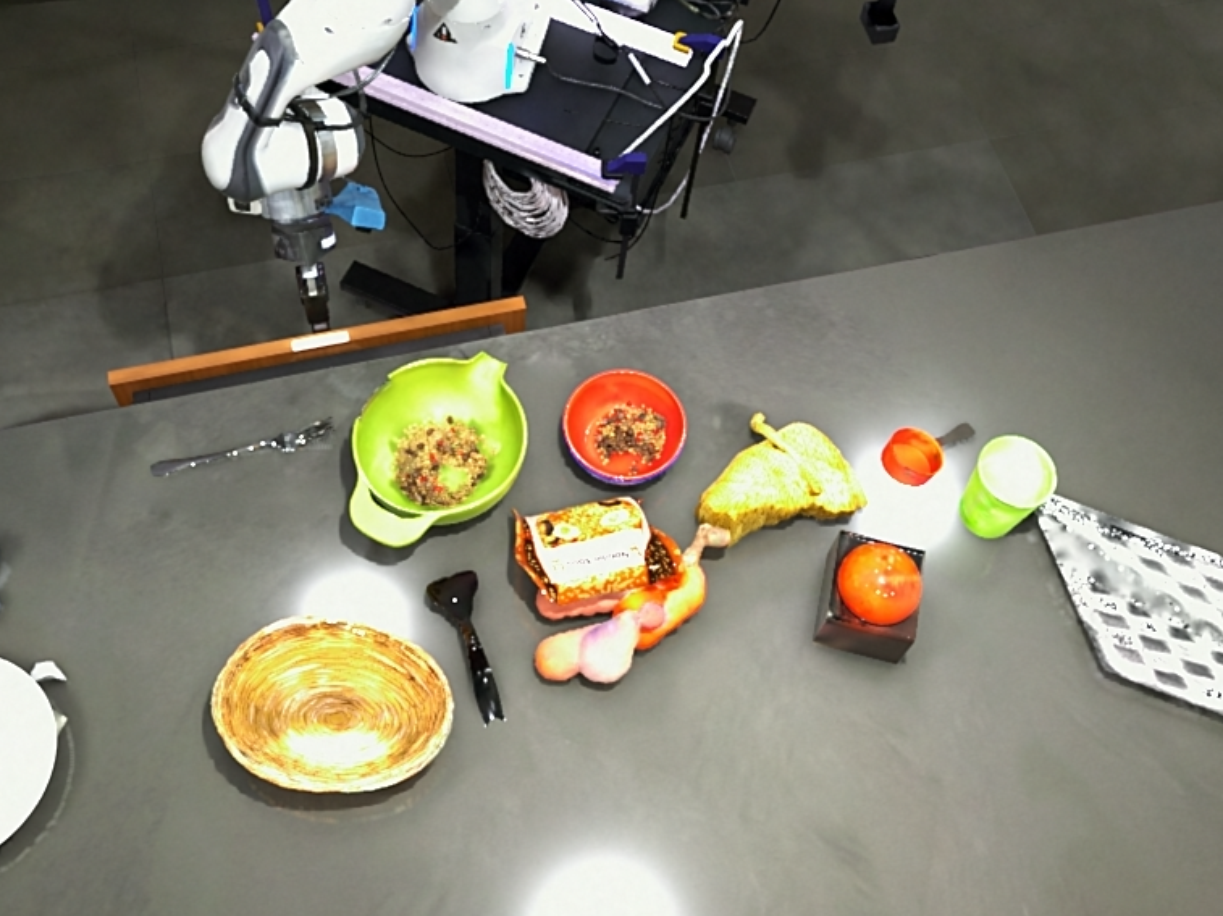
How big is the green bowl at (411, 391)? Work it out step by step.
Physical size ≈ 19.0 cm
Edge pixels: (359, 471), (523, 414)
Size in pixels = √((523 − 359)² + (471 − 414)²) = 174 px
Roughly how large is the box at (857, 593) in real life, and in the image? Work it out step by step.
Physical size ≈ 10.9 cm
Edge pixels: (822, 585), (919, 609)
Size in pixels = √((919 − 822)² + (609 − 585)²) = 100 px
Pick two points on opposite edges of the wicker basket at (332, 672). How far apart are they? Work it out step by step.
Physical size ≈ 23.1 cm
Edge pixels: (214, 702), (452, 702)
Size in pixels = 452 − 214 = 238 px
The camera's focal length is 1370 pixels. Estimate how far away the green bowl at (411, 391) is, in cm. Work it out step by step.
Depth = focal length × physical size ÷ size in pixels = 1370 × 19.0 ÷ 174 = 149.6 cm
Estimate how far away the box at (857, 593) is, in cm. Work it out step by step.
Depth = focal length × physical size ÷ size in pixels = 1370 × 10.9 ÷ 100 = 149.3 cm
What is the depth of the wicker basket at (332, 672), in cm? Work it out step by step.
Depth = focal length × physical size ÷ size in pixels = 1370 × 23.1 ÷ 238 = 133.0 cm
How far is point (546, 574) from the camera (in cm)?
143.0
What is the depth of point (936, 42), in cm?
325.8
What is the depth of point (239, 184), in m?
1.514
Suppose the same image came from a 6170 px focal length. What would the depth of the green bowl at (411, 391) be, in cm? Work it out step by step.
Depth = focal length × physical size ÷ size in pixels = 6170 × 19.0 ÷ 174 = 673.7 cm
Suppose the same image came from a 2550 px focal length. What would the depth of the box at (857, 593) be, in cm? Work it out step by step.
Depth = focal length × physical size ÷ size in pixels = 2550 × 10.9 ÷ 100 = 277.9 cm
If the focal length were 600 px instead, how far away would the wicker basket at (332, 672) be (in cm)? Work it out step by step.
Depth = focal length × physical size ÷ size in pixels = 600 × 23.1 ÷ 238 = 58.2 cm
